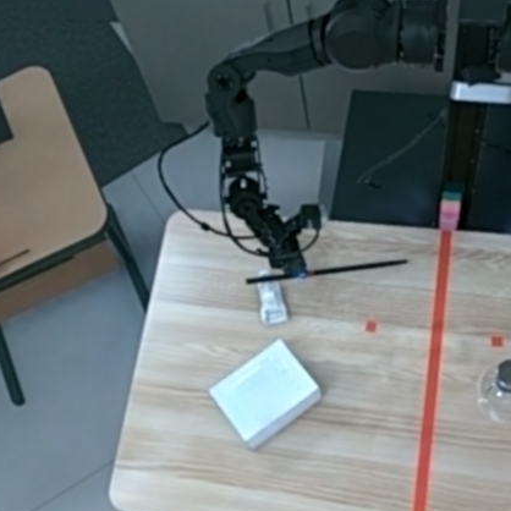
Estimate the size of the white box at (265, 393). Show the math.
Physical span: about 15.3 cm
Opposite edges: (230, 420), (301, 367)
Span in pixels = sqrt((301 - 230)^2 + (420 - 367)^2) = 89 px
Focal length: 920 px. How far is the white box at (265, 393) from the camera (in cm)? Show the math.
Depth = focal length * physical span / span in pixels = 920 * 15.3 / 89 = 158.2 cm
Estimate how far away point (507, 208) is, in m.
1.949
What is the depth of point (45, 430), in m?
2.502
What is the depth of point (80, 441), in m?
2.468
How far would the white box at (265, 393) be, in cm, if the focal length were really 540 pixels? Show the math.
Depth = focal length * physical span / span in pixels = 540 * 15.3 / 89 = 92.8 cm
